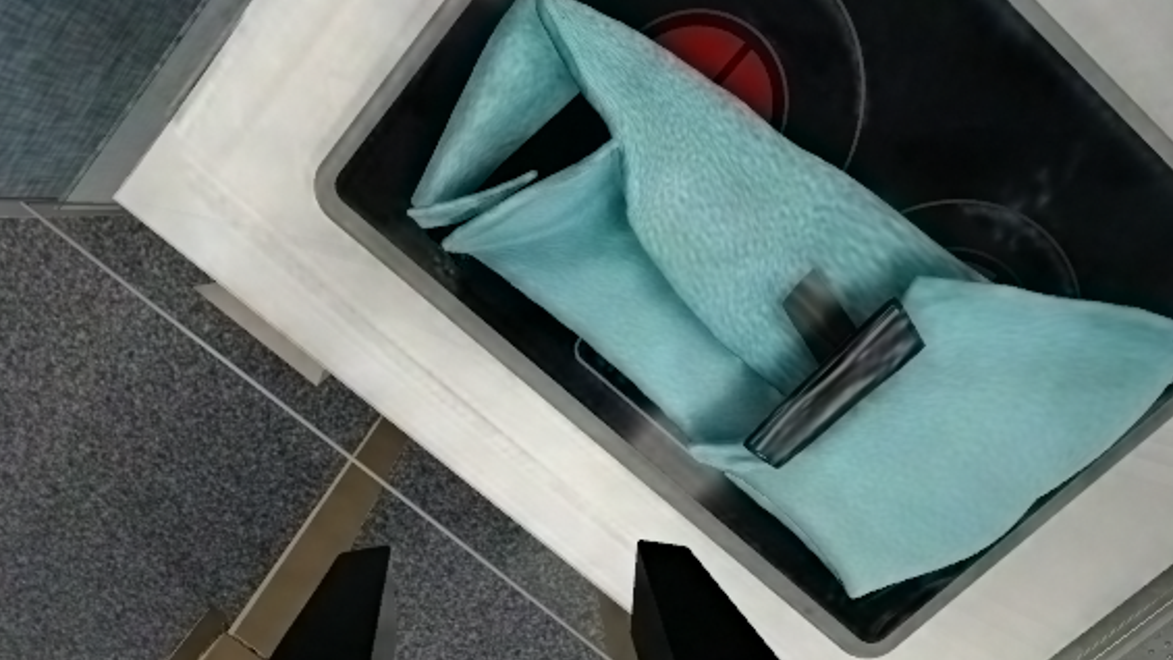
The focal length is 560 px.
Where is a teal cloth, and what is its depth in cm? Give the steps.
Position in the image: (706, 229)
Edges: (434, 155), (1069, 478)
Size in pixels = √((1069 − 434)² + (478 − 155)²) = 712 px
Real size ≈ 21.0 cm
Depth = focal length × real size ÷ size in pixels = 560 × 21.0 ÷ 712 = 16.5 cm
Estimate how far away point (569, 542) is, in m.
0.21
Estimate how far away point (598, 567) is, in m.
0.22
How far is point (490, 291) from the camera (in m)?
0.19
